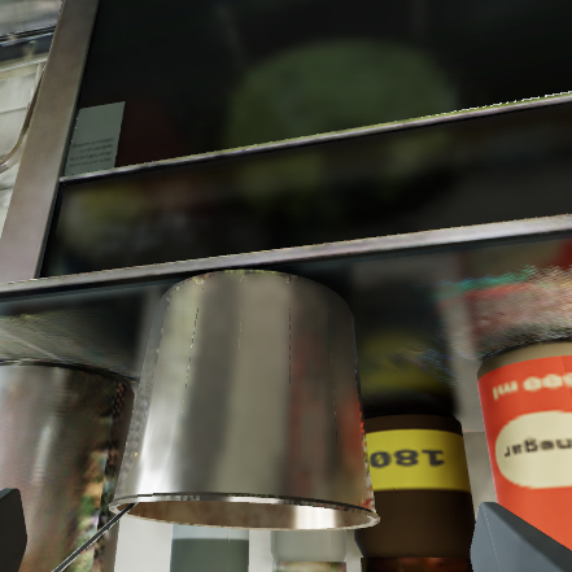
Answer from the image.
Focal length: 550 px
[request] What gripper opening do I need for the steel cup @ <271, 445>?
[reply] 6.5 cm
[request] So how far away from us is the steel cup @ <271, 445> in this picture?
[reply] 13.6 cm
